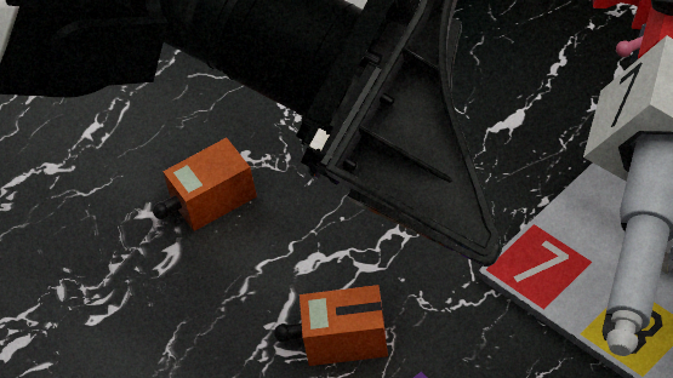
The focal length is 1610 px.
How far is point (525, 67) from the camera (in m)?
1.053
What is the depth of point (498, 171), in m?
1.003
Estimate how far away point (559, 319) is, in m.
0.920
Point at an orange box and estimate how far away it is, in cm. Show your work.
Pixel: (343, 314)
Endpoints: (274, 334), (383, 320)
Size in the image = √((383 − 274)² + (334 − 320)²) = 110 px
True size ≈ 6.5 cm
Depth = focal length × true size / size in the image = 1610 × 6.5 / 110 = 95.1 cm
